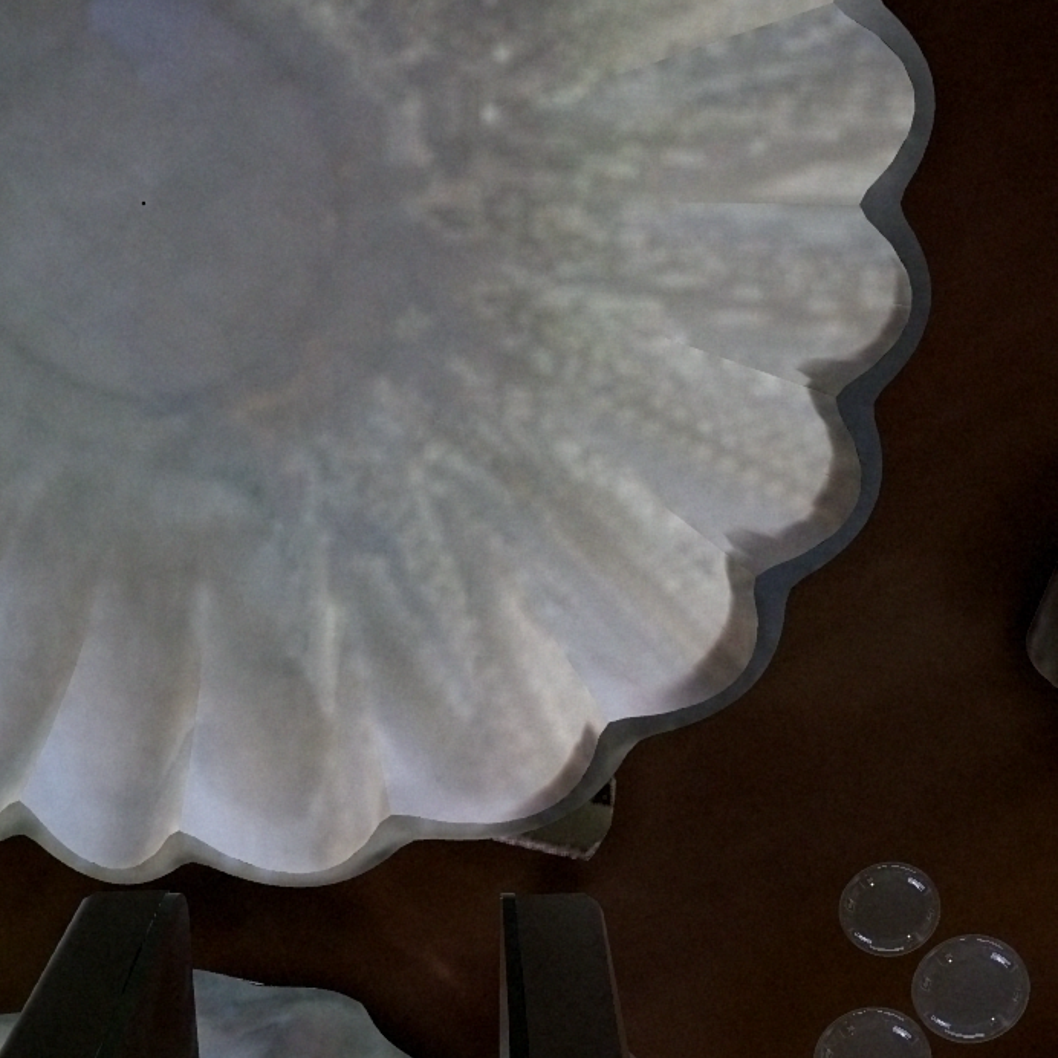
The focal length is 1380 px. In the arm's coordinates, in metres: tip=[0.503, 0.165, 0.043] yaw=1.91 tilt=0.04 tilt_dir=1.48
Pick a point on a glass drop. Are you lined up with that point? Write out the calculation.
Glass drop: pixel (889, 893)
Where the gripper would land: (369, 714)
Offset right in the picture ≈ 0.077 m
Offset up in the picture ≈ -0.050 m
Picture right, in the arm's axes = (cos(yaw), sin(yaw)) = (cos(1.91), sin(1.91)) = (-0.333, 0.943)
Picture up, in the arm's axes = (-sin(yaw), cos(yaw)) = (-0.943, -0.333)
Move = offset right × picture right + offset up × picture up = 0.077 × (-0.333, 0.943) + (-0.050) × (-0.943, -0.333) = (0.022, 0.089) m
Target = tip + move = (0.503, 0.165) + (0.022, 0.089) = (0.525, 0.254) m
Length of the move = √(0.022² + 0.089²) = 0.092 m
Lined up (within 0.02 m)? 0.092 ≥ 0.02, so no
